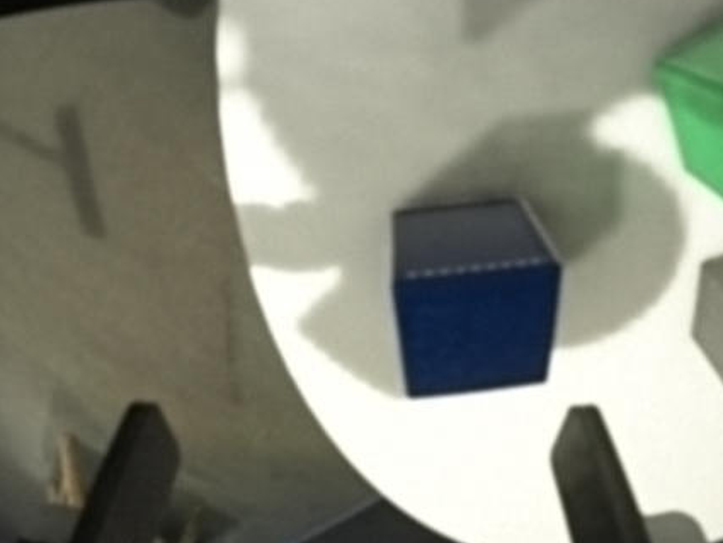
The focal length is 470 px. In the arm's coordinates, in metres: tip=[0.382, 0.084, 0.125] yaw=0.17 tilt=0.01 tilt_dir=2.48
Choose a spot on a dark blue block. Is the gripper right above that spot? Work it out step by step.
Dark blue block: at (494, 308)
Spot straight below the gripper: (370, 212)
Error right in the picture ≈ 0.039 m
Error up in the picture ≈ -0.007 m
Picture right, in the arm's axes = (cos(yaw), sin(yaw)) = (cos(0.17), sin(0.17)) = (0.986, 0.169)
Picture up, in the arm's axes = (-sin(yaw), cos(yaw)) = (-0.169, 0.986)
Move = error right × picture right + error up × picture up = 0.039 × (0.986, 0.169) + (-0.007) × (-0.169, 0.986) = (0.040, 0.000) m
New position = tip + move = (0.382, 0.084) + (0.040, 0.000) = (0.422, 0.084) m
Distance to move = √(0.040² + 0.000²) = 0.040 m
Lined up (within 0.02 m)? 0.040 ≥ 0.02, so no
